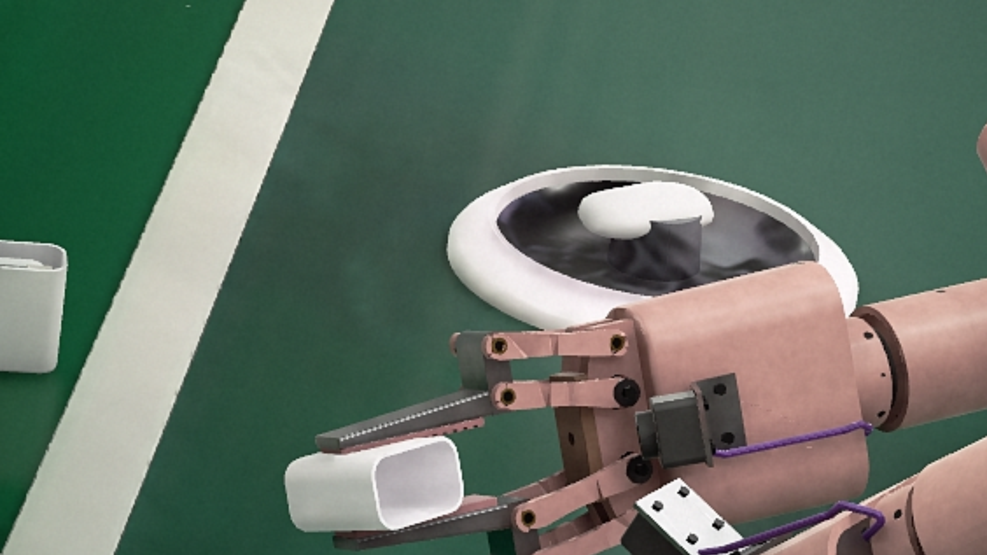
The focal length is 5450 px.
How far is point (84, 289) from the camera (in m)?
2.25
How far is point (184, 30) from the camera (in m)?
2.54
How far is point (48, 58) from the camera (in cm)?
248.8
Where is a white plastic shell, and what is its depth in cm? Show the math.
Pixel: (427, 466)
Opposite edges: (289, 501), (461, 475)
Size in pixels = √((461 - 289)² + (501 - 475)²) = 174 px
Physical size ≈ 6.2 cm
Depth = focal length × physical size / size in pixels = 5450 × 6.2 / 174 = 194.2 cm
